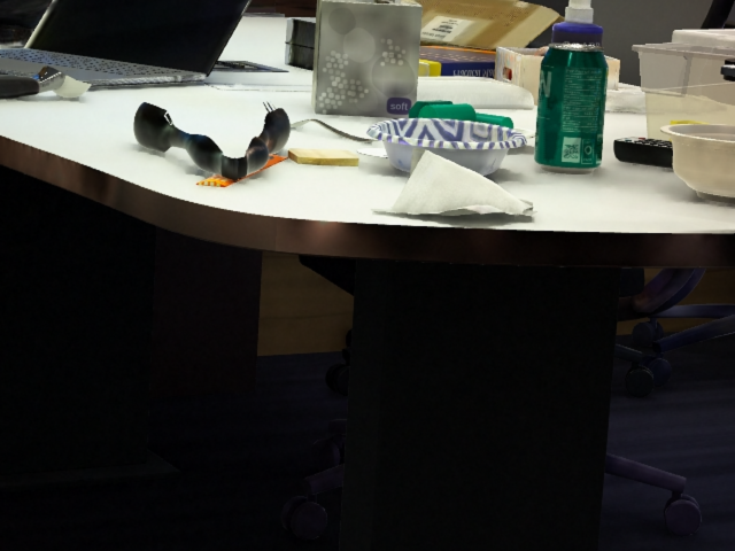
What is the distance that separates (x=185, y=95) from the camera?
2.57 meters

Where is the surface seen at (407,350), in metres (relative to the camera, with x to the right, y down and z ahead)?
(0.042, 0.081, 2.278)

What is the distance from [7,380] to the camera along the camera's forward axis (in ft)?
11.50

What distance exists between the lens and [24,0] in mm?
3099

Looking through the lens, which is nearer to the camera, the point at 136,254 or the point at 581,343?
the point at 581,343

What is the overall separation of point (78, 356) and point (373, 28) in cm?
129.5

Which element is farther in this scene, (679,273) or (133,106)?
(679,273)

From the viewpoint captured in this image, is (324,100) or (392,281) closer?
(392,281)

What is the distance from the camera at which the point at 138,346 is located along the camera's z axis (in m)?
3.61

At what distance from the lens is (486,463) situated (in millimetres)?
2355

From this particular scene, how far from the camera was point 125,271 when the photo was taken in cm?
356.9

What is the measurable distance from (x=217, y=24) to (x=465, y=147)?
0.89 m

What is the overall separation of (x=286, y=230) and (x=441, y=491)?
71.0 centimetres

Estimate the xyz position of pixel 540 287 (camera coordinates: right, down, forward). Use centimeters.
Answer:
(19.1, 1.3, 234.5)

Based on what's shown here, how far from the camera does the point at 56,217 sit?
137.50 inches

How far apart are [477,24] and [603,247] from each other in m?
1.39

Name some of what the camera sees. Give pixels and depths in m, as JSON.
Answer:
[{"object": "green soda can", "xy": [563, 139], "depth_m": 2.043}, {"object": "remote control", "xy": [634, 150], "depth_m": 2.152}, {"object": "crumpled white napkin", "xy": [458, 189], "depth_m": 1.740}]

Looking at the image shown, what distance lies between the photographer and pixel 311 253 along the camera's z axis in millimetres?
1694
